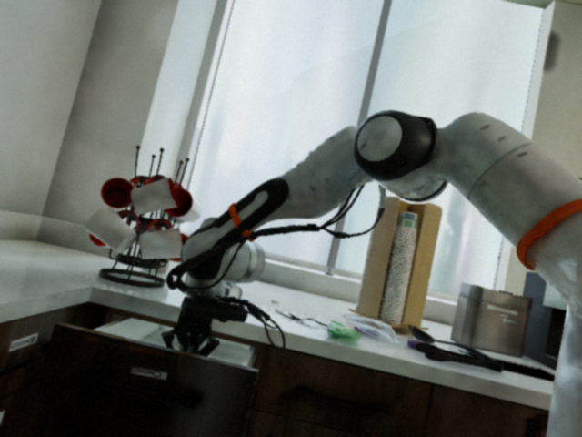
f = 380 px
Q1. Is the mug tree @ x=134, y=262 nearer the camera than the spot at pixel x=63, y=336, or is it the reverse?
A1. the spot at pixel x=63, y=336

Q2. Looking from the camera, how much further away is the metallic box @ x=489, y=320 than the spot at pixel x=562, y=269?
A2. 0.96 m

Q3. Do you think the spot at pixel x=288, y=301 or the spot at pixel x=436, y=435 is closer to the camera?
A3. the spot at pixel x=436, y=435

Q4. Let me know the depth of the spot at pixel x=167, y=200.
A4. 1.05 m

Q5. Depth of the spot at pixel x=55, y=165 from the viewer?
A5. 1.61 m

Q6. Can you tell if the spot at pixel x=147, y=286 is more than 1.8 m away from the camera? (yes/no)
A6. no

